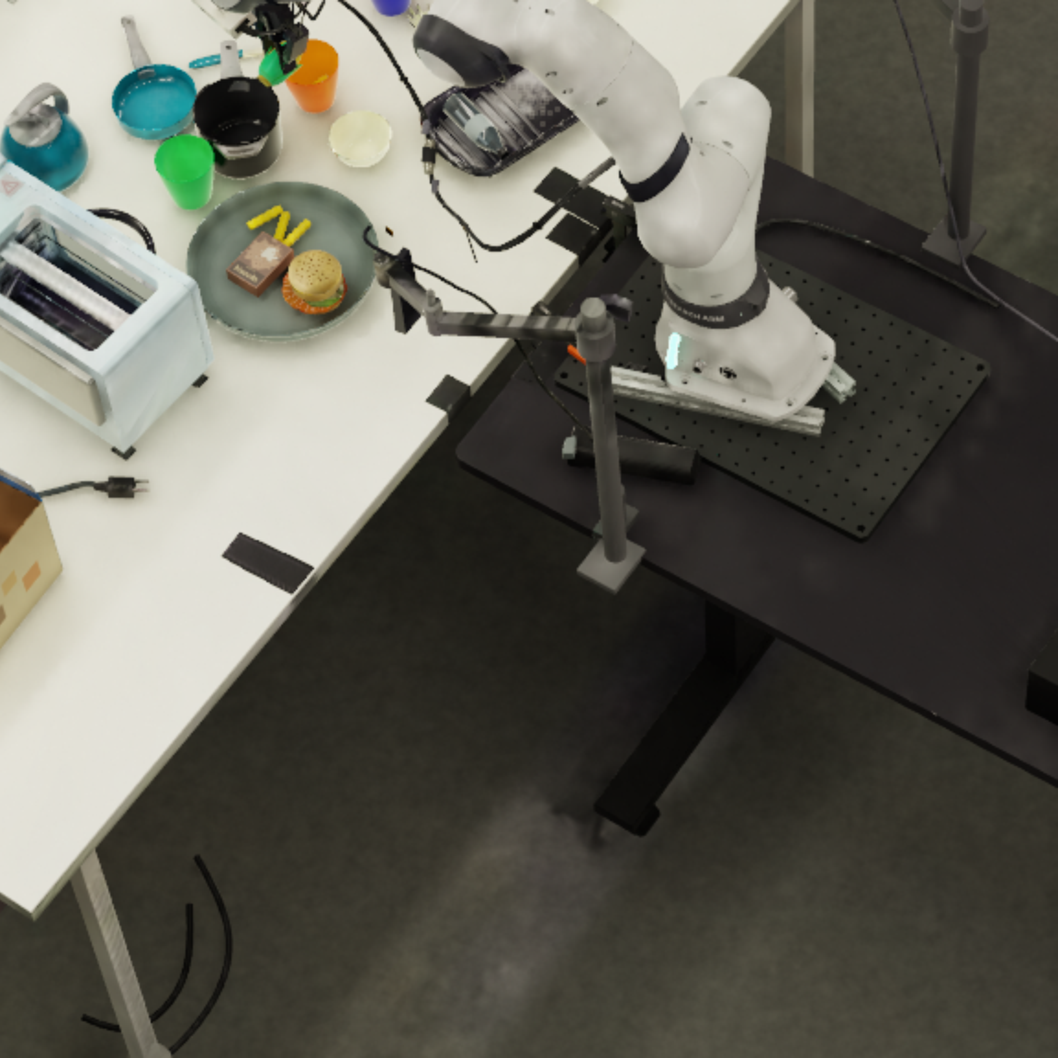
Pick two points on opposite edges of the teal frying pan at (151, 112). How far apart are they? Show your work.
Real size ≈ 9.3 cm
Opposite edges: (125, 75), (194, 84)
Size in the image = √((194 - 125)² + (84 - 75)²) = 70 px
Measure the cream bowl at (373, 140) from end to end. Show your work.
Real size ≈ 8.1 cm
Opposite edges: (329, 138), (391, 138)
Size in the image = 391 - 329 = 62 px
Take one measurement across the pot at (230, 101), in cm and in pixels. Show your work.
Real size ≈ 11.5 cm
Opposite edges: (196, 128), (274, 91)
Size in the image = √((274 - 196)² + (128 - 91)²) = 86 px
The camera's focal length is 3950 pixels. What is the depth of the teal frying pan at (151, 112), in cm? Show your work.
Distance from the camera = focal length × real size / size in the image = 3950 × 9.3 / 70 = 524.8 cm
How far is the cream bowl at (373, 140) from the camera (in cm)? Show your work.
Distance from the camera = focal length × real size / size in the image = 3950 × 8.1 / 62 = 516.0 cm
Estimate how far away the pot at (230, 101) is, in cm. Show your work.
Distance from the camera = focal length × real size / size in the image = 3950 × 11.5 / 86 = 528.2 cm
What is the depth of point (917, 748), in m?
5.523
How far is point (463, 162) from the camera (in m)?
5.127
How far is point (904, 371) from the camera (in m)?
4.888
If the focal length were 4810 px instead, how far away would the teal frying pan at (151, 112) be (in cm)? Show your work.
Distance from the camera = focal length × real size / size in the image = 4810 × 9.3 / 70 = 639.0 cm
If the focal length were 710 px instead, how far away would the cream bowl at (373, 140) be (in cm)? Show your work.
Distance from the camera = focal length × real size / size in the image = 710 × 8.1 / 62 = 92.8 cm
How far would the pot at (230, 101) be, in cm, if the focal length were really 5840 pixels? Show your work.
Distance from the camera = focal length × real size / size in the image = 5840 × 11.5 / 86 = 780.9 cm
